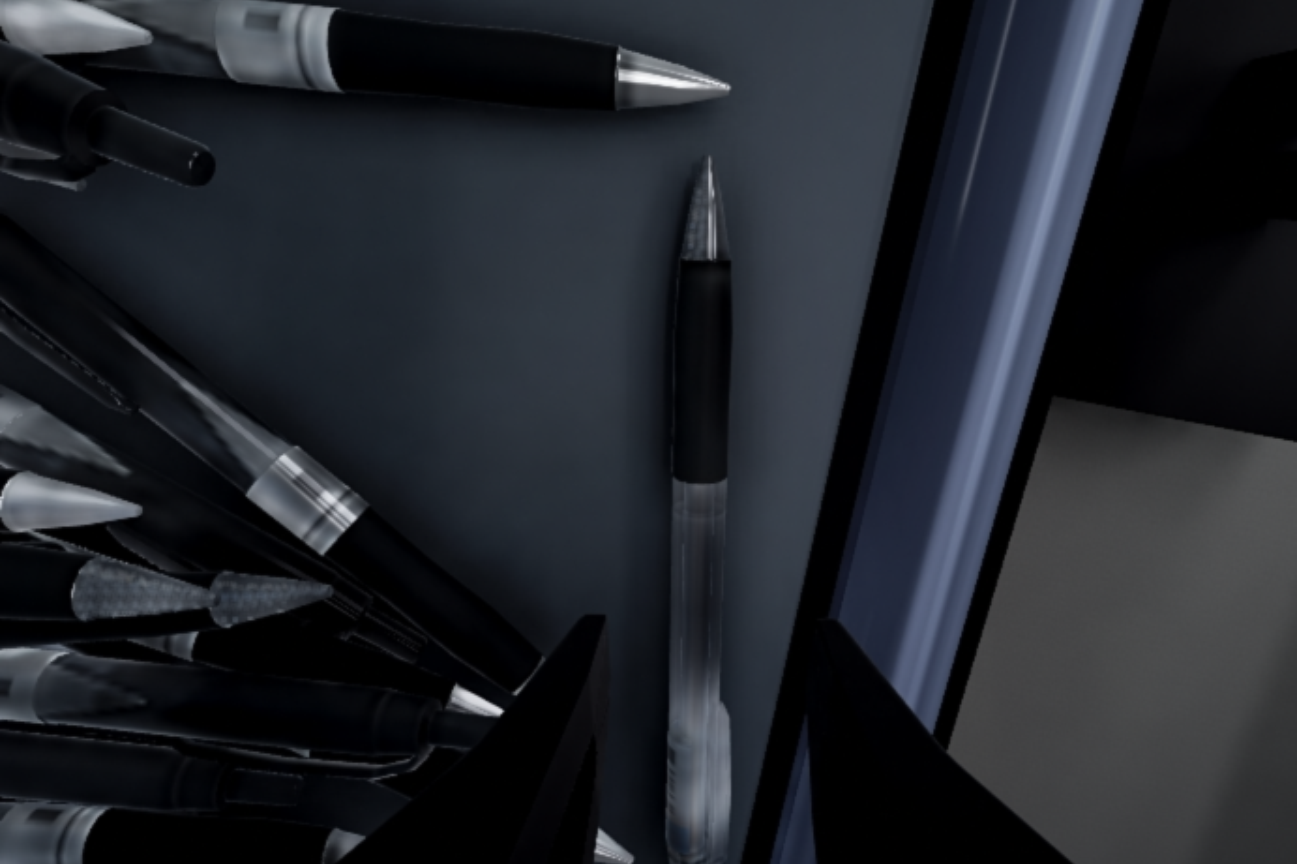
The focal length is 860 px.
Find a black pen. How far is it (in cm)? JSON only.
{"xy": [297, 726], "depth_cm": 12.6}
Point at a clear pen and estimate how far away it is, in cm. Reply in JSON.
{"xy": [701, 720], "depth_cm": 15.1}
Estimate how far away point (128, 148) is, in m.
0.091
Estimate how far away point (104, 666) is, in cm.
13.2
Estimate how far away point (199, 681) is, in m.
0.130
